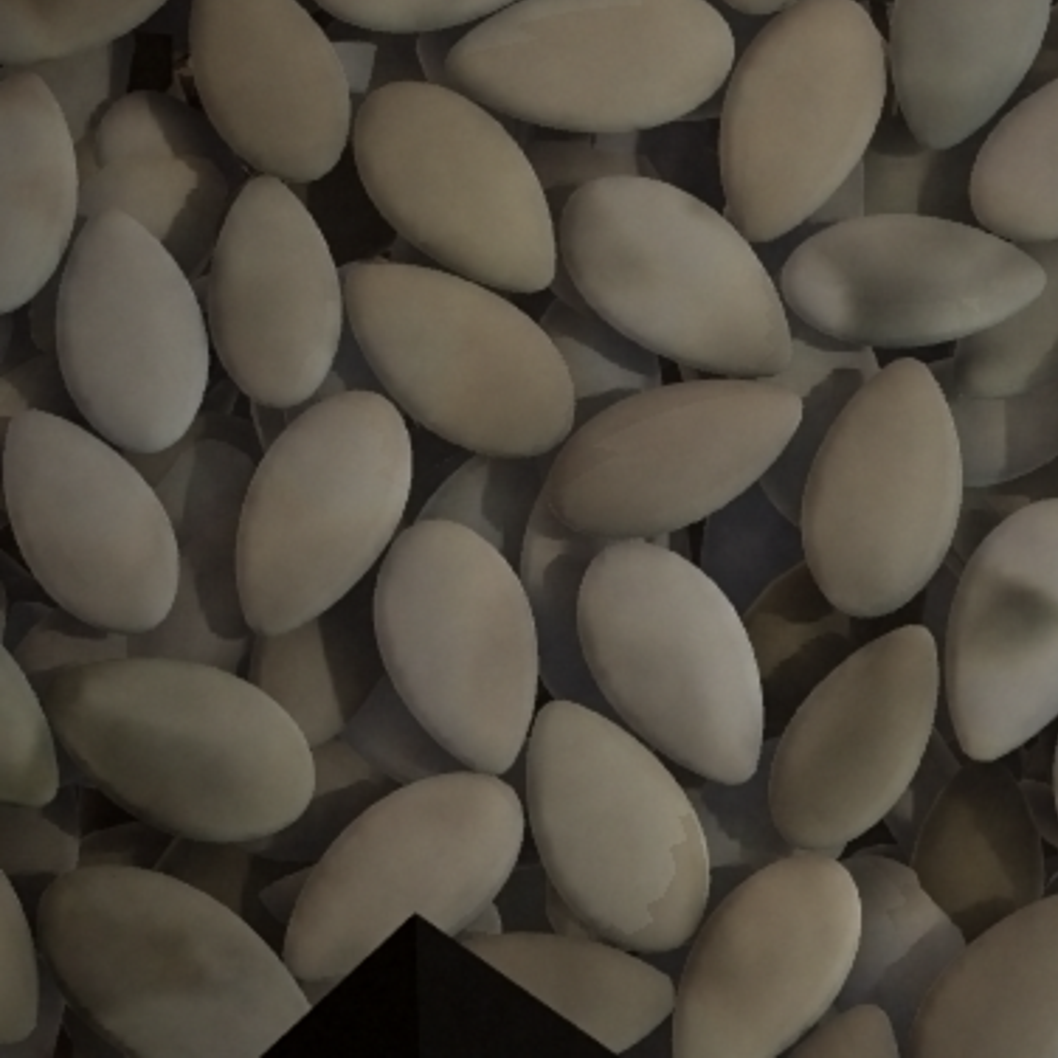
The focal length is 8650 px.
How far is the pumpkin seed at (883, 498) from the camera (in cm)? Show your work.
Real size ≈ 1.7 cm
Opposite edges: (832, 601), (939, 386)
Apparent size = √((939 - 832)² + (601 - 386)²) = 240 px
Depth = focal length · real size / apparent size = 8650 · 1.7 / 240 = 61.3 cm
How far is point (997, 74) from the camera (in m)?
0.590
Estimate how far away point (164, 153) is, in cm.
59.2
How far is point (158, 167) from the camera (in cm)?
59.1
